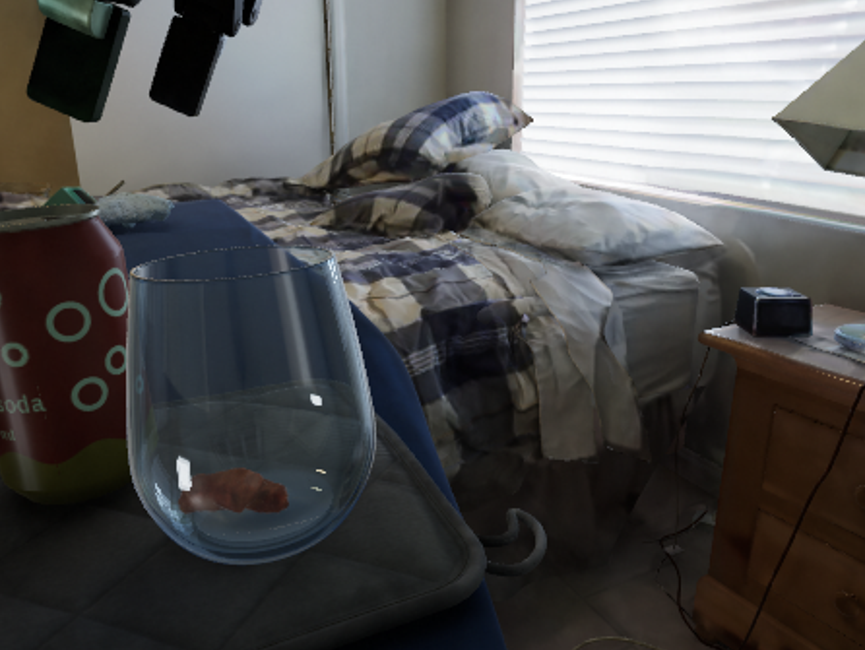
Query: how wide would u say the black alarm clock located at [751, 317] is
Measure in cm.
Result: Around 9 centimetres, I'd say.
Query: the glass cup located at [241, 346] how wide
Measure in cm.
Result: I'd put it at 8 centimetres.
Query: How long is the glass cup located at [241, 346] at its longest point? Measure in cm.
Result: Best guess, 12 centimetres.
Query: The plaid pillow located at [445, 167] and the black alarm clock located at [751, 317]: distance? Measure in cm.
Result: That's roughly 120 centimetres.
